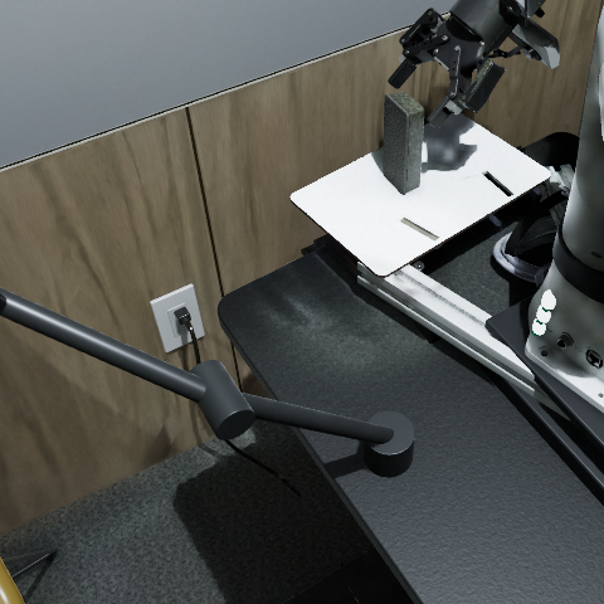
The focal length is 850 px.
**Question:** Estimate depth: the rectangular block. (in mm)
**Answer:** about 1041 millimeters

**Question:** How far does the rectangular block extend at its longest in mm?
**Answer:** about 134 millimeters

